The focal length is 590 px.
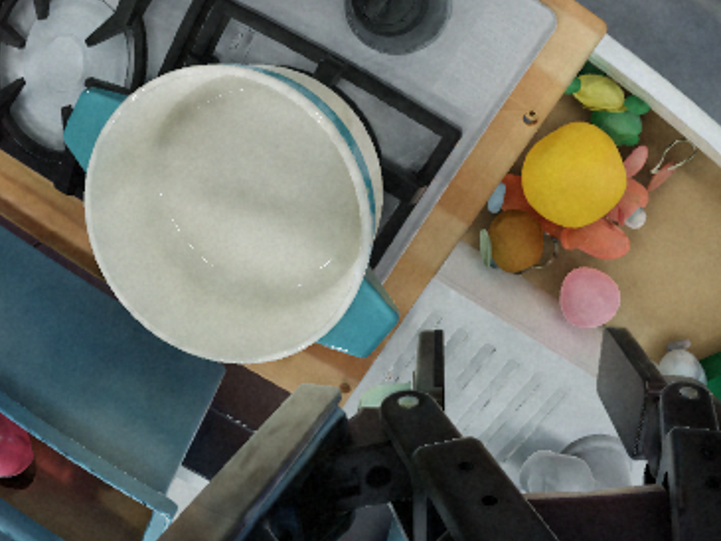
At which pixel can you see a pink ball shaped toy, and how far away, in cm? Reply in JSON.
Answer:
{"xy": [597, 301], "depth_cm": 35.9}

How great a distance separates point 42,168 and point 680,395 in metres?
0.336

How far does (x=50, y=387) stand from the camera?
22.2 cm

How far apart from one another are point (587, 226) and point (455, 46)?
0.523 feet

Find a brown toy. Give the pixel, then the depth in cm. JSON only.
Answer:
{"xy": [516, 231], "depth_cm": 35.9}

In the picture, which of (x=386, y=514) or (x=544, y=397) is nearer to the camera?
(x=386, y=514)

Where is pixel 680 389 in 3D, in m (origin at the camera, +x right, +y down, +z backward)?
(0.068, 0.025, -0.111)

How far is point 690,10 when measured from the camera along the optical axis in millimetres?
702

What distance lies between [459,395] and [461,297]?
0.216 feet

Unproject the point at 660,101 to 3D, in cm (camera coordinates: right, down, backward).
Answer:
(15.4, -9.2, -27.1)

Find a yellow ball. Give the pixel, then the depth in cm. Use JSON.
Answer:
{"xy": [571, 180], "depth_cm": 31.3}

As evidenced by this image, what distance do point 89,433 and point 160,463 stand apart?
0.032 meters

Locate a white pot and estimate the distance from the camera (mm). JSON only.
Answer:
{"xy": [287, 180], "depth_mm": 271}

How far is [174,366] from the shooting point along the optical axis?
0.931 feet

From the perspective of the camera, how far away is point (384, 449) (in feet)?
0.368

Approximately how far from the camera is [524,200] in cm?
36.6

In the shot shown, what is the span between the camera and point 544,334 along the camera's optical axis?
34.1 centimetres

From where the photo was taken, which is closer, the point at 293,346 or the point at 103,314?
the point at 293,346

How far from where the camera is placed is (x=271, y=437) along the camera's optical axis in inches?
3.92

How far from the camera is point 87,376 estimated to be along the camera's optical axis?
0.793 ft

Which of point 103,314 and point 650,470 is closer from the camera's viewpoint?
point 650,470
